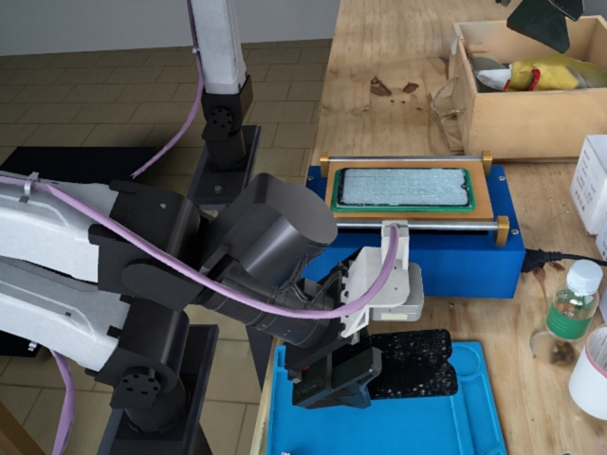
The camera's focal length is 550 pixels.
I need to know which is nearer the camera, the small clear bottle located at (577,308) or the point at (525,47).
small clear bottle located at (577,308)
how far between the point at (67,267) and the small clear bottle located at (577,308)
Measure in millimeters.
507
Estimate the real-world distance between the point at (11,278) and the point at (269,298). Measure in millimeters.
217
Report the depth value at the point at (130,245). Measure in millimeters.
384
